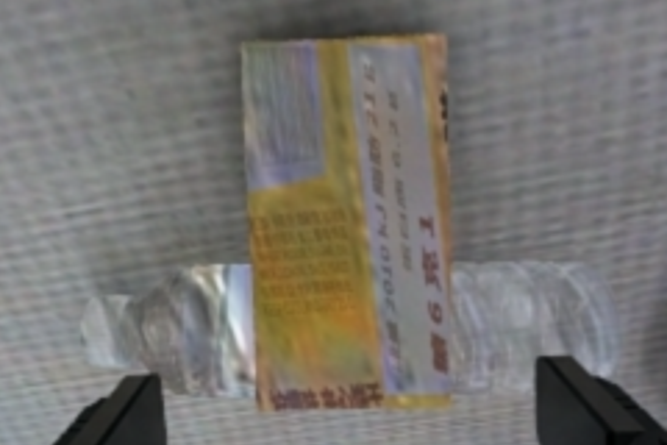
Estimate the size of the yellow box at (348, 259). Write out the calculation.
Real size ≈ 13.0 cm
Endpoints: (343, 39), (352, 408)
Size in the image = √((352 − 343)² + (408 − 39)²) = 369 px
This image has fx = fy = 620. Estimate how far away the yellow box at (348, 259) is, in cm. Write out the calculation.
Depth = focal length × real size / size in the image = 620 × 13.0 / 369 = 21.8 cm
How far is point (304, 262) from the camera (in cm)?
22.1
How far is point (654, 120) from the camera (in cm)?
25.1
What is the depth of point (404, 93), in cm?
21.5
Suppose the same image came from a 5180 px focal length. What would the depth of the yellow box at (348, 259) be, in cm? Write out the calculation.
Depth = focal length × real size / size in the image = 5180 × 13.0 / 369 = 182.5 cm
